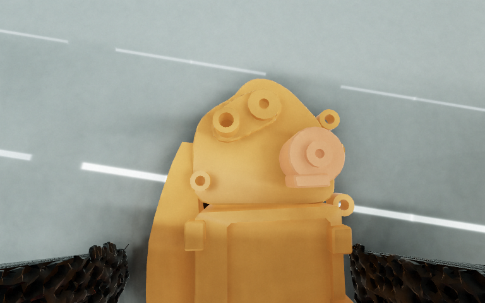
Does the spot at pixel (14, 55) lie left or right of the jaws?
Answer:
That's left.
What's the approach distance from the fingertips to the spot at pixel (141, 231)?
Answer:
0.006 m along the approach axis.
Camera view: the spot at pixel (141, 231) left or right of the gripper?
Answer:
It's left for the spot at pixel (141, 231).
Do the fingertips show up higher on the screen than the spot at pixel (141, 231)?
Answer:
No.
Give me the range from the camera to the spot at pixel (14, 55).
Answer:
The camera is 0.099 m from the spot at pixel (14, 55).
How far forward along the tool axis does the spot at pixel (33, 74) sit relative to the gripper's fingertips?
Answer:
About 0.015 m along the axis.
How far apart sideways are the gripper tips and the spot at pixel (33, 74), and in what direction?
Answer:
0.100 m to the left, more or less.
